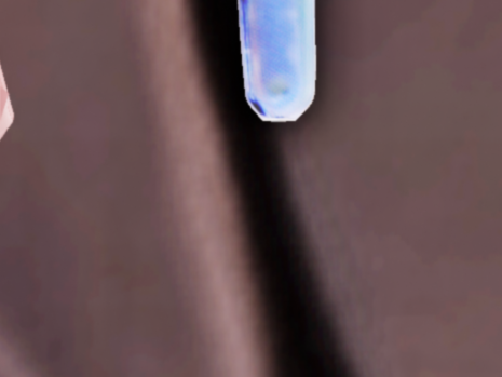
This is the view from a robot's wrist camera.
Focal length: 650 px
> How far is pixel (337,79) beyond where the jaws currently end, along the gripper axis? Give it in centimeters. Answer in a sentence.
Depth-wise, along the approach, pixel (337,79) lies in front of the fingers by 10.4 cm.
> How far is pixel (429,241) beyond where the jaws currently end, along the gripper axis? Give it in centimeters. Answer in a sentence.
Depth-wise, along the approach, pixel (429,241) lies in front of the fingers by 7.3 cm.
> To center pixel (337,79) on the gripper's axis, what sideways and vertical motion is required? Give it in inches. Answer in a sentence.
To line the gripper up with pixel (337,79) in its own frame, it should move 0.6 in to the right and 2.4 in down.
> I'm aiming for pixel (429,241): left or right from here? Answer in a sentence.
With the gripper as reference, pixel (429,241) sits to the right.
